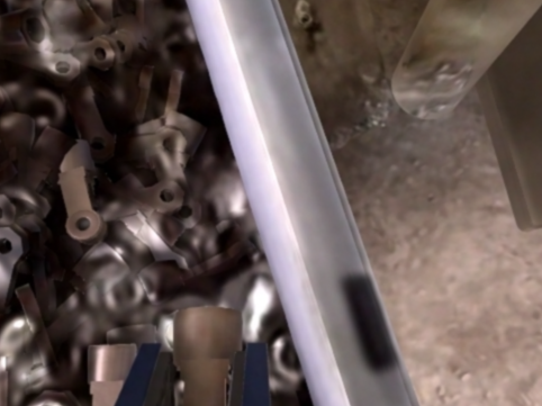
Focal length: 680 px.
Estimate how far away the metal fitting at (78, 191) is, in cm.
21.7
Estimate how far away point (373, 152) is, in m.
0.837
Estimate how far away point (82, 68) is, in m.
0.239
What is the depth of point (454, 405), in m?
0.757
